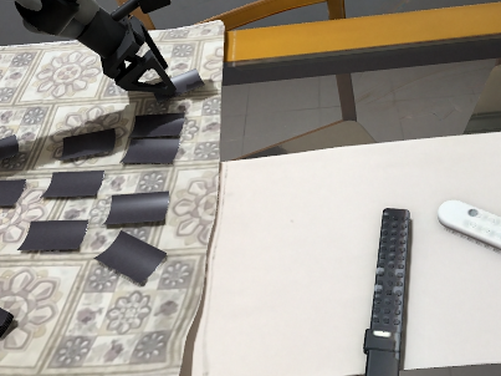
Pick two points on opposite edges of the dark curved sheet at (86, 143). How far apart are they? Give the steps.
Real size ≈ 8.0 cm
Edge pixels: (63, 148), (115, 138)
Size in pixels = √((115 − 63)² + (148 − 138)²) = 53 px
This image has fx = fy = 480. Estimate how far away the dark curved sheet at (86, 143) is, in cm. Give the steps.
Depth = focal length × real size ÷ size in pixels = 480 × 8.0 ÷ 53 = 72.5 cm
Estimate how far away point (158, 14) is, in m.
1.820
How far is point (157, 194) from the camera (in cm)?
65.4
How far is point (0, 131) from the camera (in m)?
0.775
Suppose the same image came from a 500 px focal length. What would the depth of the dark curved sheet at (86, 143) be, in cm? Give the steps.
Depth = focal length × real size ÷ size in pixels = 500 × 8.0 ÷ 53 = 75.5 cm
